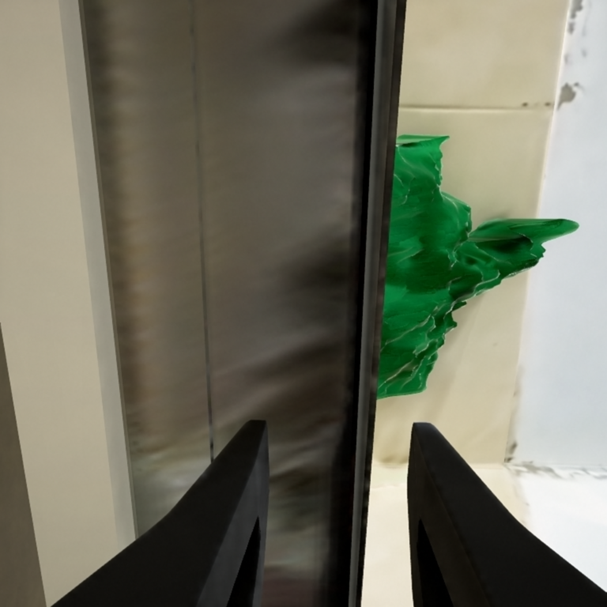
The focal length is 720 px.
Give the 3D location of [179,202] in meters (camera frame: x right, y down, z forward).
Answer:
(-0.020, -0.016, 0.114)

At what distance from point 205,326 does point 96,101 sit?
0.04 metres

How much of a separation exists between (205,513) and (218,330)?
0.05m

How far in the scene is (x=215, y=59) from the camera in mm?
105

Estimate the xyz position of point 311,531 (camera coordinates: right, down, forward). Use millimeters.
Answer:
(1, 44, 139)

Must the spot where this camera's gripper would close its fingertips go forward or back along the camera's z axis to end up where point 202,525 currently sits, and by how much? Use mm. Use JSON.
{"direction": "back", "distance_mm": 38}

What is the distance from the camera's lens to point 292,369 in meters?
0.12

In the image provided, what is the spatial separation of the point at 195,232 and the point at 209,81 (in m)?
0.02

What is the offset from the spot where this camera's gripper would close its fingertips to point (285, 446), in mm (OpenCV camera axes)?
(-9, 2, 15)

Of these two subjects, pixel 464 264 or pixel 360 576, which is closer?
pixel 360 576

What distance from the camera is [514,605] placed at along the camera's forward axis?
0.06 meters

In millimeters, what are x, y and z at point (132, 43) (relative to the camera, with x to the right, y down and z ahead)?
(-25, -37, 104)

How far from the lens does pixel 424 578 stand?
10.0 centimetres

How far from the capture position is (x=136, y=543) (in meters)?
0.07

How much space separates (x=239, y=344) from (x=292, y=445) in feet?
0.07

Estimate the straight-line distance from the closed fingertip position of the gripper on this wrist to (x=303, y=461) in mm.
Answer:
18

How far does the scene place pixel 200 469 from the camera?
134mm

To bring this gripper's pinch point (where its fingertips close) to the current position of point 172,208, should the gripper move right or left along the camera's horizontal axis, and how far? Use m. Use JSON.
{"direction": "left", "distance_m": 0.026}

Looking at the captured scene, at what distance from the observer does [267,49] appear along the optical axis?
104 millimetres

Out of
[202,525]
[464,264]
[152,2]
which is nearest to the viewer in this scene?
[202,525]

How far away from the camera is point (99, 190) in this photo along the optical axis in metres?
0.11

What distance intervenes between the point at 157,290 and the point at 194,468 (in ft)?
0.12

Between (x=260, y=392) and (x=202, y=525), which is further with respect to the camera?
(x=260, y=392)

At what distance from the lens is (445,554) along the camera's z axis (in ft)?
0.27

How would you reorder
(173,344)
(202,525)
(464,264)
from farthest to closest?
(464,264) > (173,344) > (202,525)

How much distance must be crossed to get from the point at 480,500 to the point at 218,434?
59mm

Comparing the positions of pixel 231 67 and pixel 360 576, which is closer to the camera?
pixel 231 67
